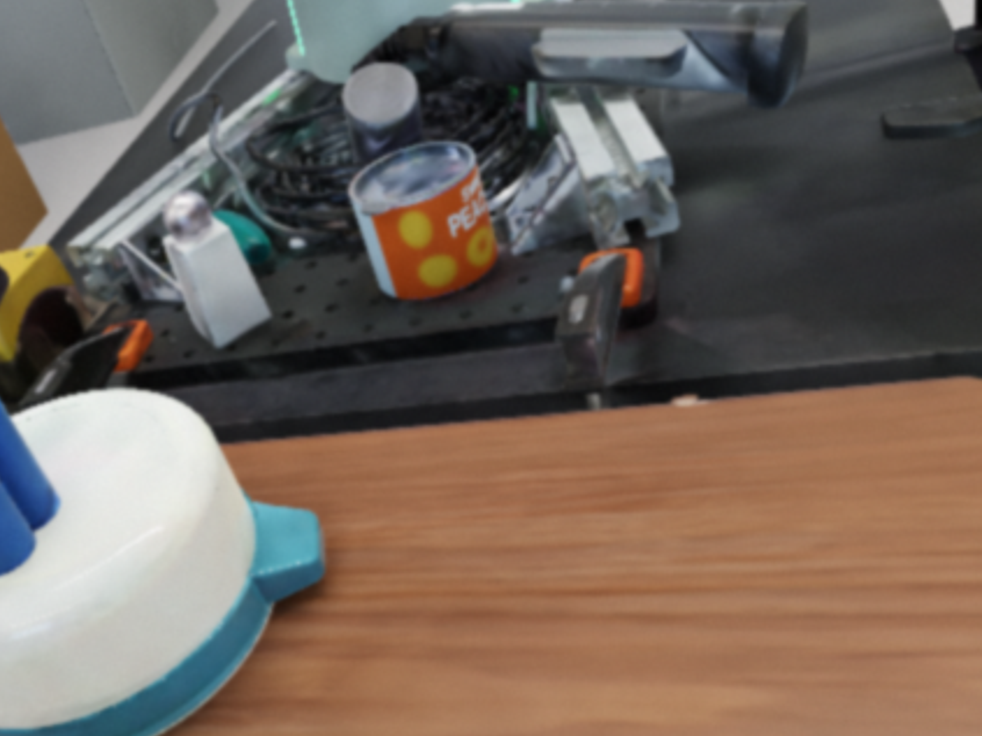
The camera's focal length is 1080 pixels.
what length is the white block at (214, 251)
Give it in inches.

3.2

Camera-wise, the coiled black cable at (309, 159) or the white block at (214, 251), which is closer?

white block

